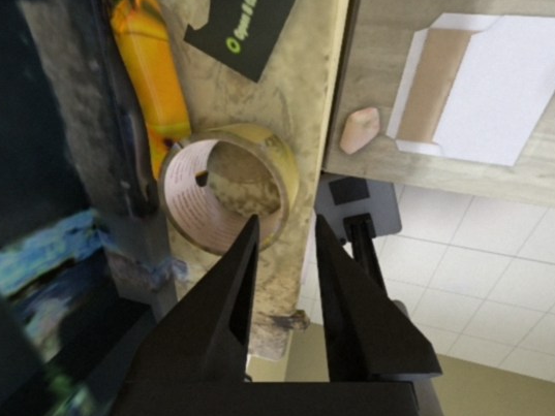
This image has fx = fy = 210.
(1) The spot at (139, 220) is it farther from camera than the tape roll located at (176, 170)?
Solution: Yes.
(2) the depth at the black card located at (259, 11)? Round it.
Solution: 5in.
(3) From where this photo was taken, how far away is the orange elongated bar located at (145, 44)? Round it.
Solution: 5in.
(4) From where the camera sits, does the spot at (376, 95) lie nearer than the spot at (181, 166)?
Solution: No.
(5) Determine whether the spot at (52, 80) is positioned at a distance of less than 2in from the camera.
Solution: No.
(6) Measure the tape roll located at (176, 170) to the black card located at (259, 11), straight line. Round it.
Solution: 4in.
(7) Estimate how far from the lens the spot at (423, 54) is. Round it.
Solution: 15in.
